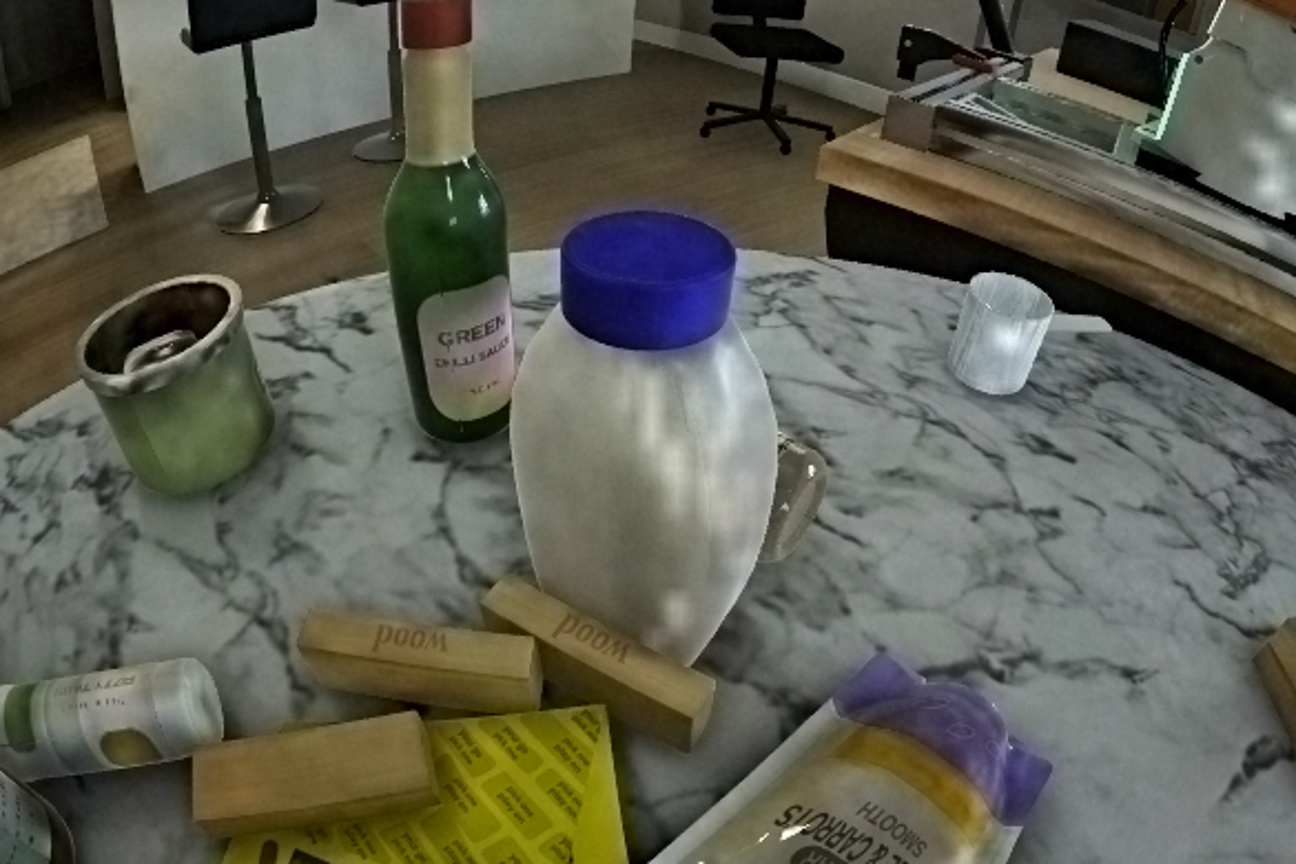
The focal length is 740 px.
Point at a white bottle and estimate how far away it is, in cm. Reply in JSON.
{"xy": [650, 523], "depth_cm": 17.4}
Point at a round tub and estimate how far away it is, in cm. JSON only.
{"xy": [202, 410], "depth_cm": 23.3}
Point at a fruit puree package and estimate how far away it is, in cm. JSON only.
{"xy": [871, 776], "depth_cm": 17.5}
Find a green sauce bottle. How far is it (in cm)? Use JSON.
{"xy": [450, 304], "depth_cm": 25.1}
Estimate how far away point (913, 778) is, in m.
0.17
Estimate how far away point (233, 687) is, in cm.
18.9
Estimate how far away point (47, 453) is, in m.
0.24
